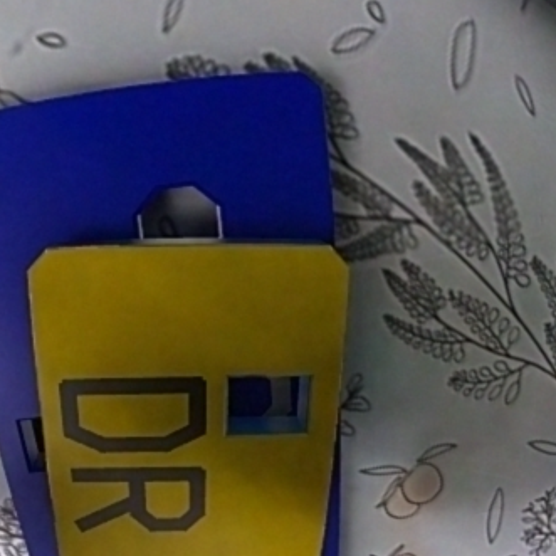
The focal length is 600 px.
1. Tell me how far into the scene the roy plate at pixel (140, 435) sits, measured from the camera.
I'd estimate 8.5 cm.
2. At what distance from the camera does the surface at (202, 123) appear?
The camera is 8.5 cm from the surface at (202, 123).
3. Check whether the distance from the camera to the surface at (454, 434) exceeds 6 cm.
yes
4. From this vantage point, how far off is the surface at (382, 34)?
9.4 cm from the camera.
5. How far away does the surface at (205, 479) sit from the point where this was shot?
Estimated at 8.8 cm.
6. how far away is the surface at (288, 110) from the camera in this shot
About 8.7 cm from the camera.
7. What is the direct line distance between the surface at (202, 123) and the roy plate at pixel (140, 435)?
Best guess: 4.7 cm.
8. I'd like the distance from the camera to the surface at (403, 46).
Depth: 9.5 cm.
